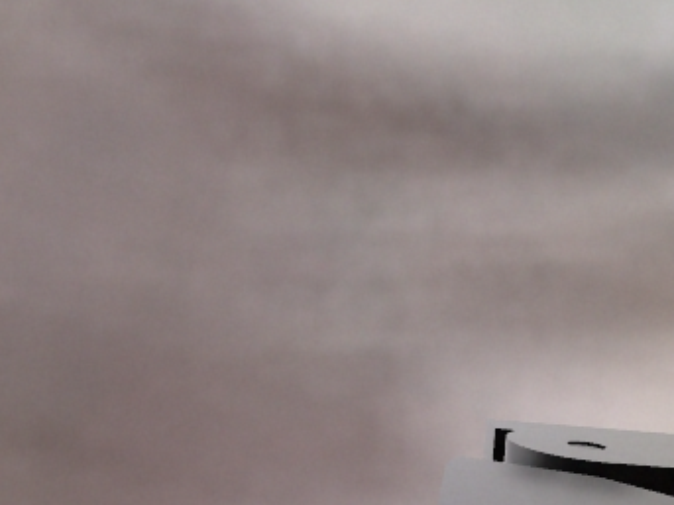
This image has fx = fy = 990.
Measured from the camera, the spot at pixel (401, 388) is 193 millimeters away.
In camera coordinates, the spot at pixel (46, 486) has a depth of 165 millimeters.
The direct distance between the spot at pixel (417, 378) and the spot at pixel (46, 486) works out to 73 millimeters.
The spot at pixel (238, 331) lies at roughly 178 millimeters from the camera.
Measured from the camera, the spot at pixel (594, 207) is 209 millimeters away.
